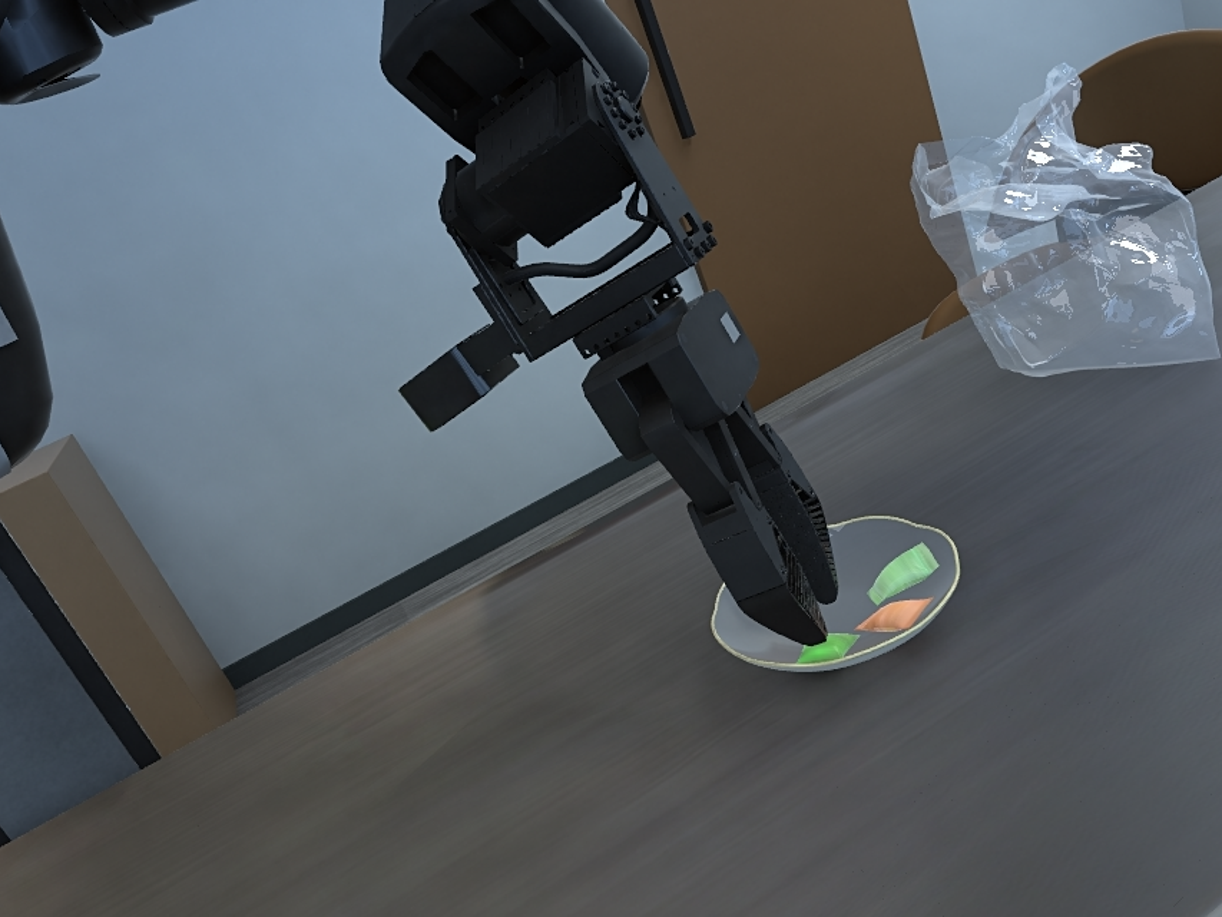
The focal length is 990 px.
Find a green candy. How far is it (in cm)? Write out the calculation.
Location: (893, 579)
Edge pixels: (869, 595), (931, 554)
Apparent size = sqrt((931 - 869)^2 + (595 - 554)^2) = 74 px
True size: about 4.6 cm
Distance = focal length * true size / apparent size = 990 * 4.6 / 74 = 61.5 cm
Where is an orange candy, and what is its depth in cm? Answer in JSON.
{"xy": [898, 612], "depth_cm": 56.6}
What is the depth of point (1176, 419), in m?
0.684
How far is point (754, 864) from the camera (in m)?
0.467
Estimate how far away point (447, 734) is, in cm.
66.8
